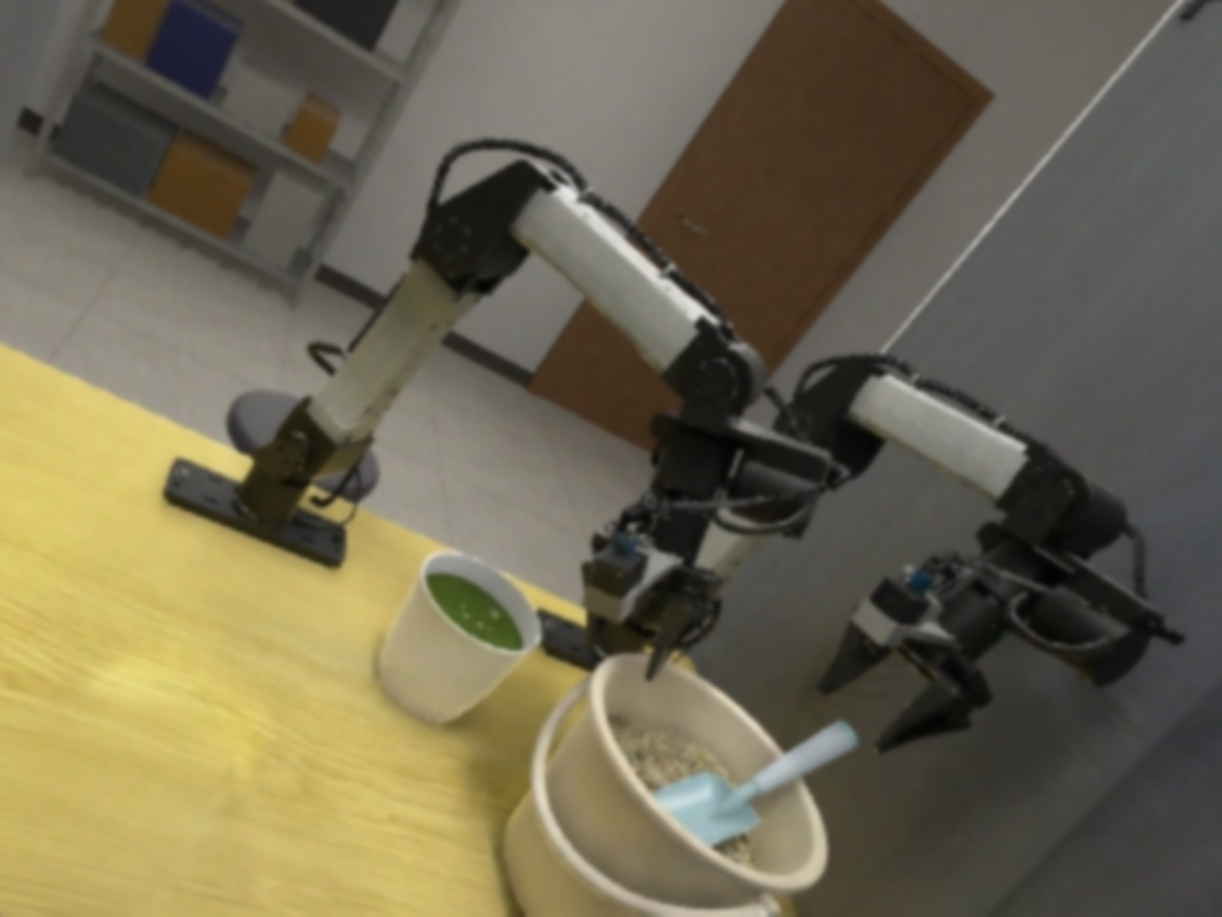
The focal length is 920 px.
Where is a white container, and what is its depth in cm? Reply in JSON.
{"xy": [424, 665], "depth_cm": 83.0}
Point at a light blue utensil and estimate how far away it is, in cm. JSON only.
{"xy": [719, 820], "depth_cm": 76.7}
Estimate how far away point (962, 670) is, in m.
0.73
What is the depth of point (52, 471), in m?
0.87
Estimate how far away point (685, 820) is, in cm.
77.0
